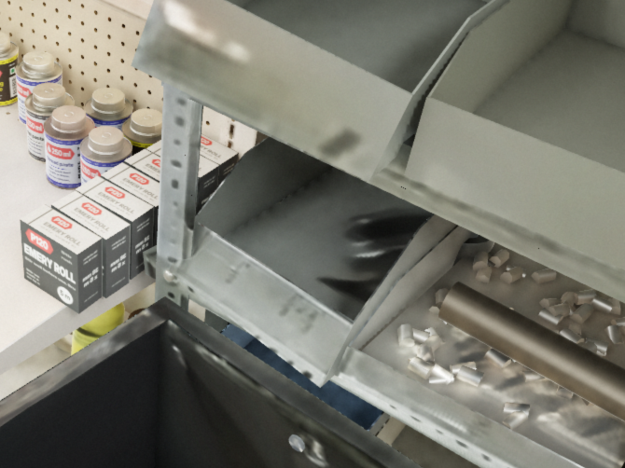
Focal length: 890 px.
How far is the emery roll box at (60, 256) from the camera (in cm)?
98.1
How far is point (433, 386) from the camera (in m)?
0.85
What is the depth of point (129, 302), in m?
1.44
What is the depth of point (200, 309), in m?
1.33
